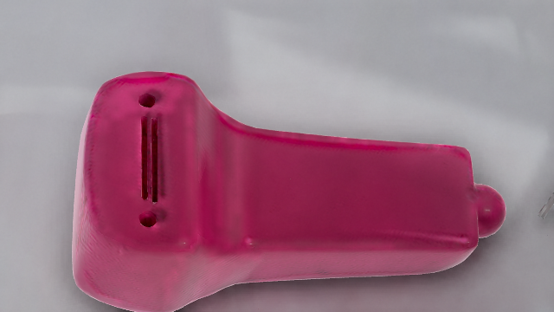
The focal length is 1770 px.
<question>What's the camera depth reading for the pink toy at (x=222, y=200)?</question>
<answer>478 mm</answer>
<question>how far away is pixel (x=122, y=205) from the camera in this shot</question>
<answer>459 mm</answer>
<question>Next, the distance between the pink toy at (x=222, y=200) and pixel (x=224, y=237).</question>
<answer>11 mm</answer>
